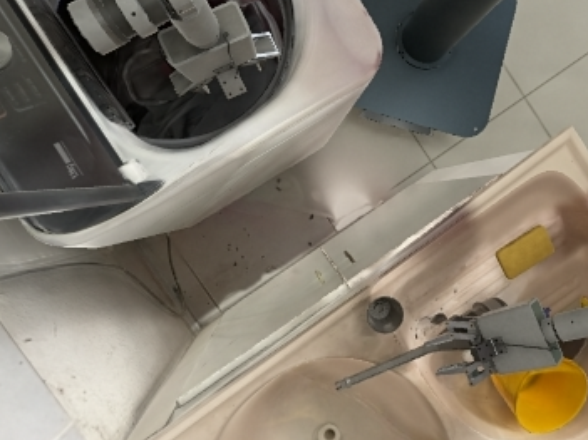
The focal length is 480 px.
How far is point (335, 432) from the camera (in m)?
1.091
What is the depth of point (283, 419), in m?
1.062
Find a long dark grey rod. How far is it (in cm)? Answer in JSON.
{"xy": [446, 345], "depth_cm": 90.0}
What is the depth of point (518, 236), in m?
0.963
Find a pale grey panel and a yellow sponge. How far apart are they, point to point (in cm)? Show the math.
Pale grey panel: pixel (277, 318), depth: about 100.2 cm
Yellow sponge: pixel (511, 255), depth: about 95.0 cm
Offset in the image plane: about 48.9 cm
Depth offset = 100.2 - 95.0 = 5.2 cm
Total distance = sqrt(offset in the image plane^2 + depth offset^2) = sqrt(48.9^2 + 5.2^2) = 49.2 cm
